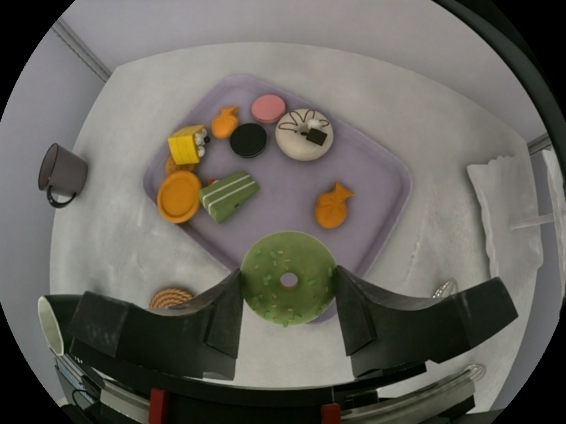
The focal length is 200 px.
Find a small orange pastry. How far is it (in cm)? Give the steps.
Position in the image: (335, 211)
Endpoints: (319, 196), (346, 215)
Span in pixels = √((346 - 319)² + (215 - 196)²) = 33 px
Real span ≈ 3.6 cm
Distance = focal length · real span / span in pixels = 200 · 3.6 / 33 = 21.8 cm
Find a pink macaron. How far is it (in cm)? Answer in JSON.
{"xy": [264, 111], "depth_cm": 24.1}
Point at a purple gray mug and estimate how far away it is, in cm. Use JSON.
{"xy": [58, 170], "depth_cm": 18.8}
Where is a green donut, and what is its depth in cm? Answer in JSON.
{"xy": [302, 247], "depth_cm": 12.7}
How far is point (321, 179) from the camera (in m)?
0.234
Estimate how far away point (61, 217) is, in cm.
25.5
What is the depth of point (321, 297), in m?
0.123
